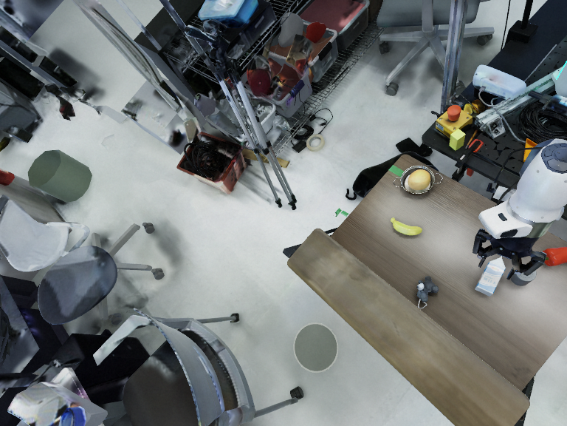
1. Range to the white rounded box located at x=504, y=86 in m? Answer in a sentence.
The picture puts the white rounded box located at x=504, y=86 at a depth of 0.98m.
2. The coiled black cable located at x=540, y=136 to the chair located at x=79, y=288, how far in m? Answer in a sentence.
The 3D distance between the coiled black cable located at x=540, y=136 and the chair located at x=79, y=288 comes to 2.01m.
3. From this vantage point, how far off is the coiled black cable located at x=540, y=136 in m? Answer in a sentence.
In this image, the depth of the coiled black cable located at x=540, y=136 is roughly 0.95m.
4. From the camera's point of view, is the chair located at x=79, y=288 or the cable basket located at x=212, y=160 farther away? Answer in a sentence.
Given the cable basket located at x=212, y=160 and the chair located at x=79, y=288, the farther one from the lens is the cable basket.
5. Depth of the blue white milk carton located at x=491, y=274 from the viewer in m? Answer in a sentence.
The camera's distance to the blue white milk carton located at x=491, y=274 comes out to 0.88m.
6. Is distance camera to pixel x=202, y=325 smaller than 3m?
Yes
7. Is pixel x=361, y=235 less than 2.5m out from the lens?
Yes
